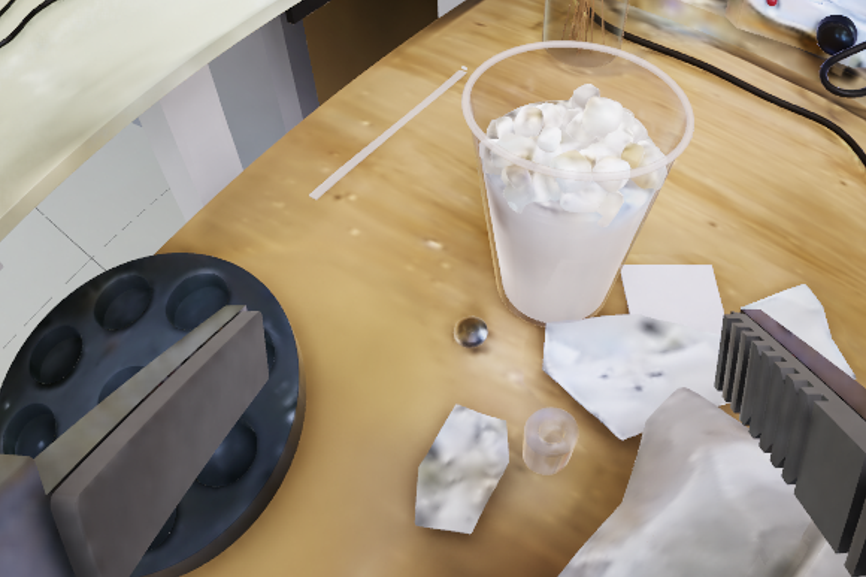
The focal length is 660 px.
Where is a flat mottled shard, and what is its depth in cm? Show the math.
Pixel: (456, 470)
Edge pixels: (430, 527), (489, 415)
Span in the image = √((489 - 430)² + (527 - 415)²) = 127 px
True span ≈ 5.9 cm
Depth = focal length · true span / span in the image = 660 · 5.9 / 127 = 30.7 cm
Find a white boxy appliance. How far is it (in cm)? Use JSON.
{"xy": [823, 29], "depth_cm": 43.2}
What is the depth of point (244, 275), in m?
0.331
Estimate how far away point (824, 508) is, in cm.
6.5
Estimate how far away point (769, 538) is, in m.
0.163
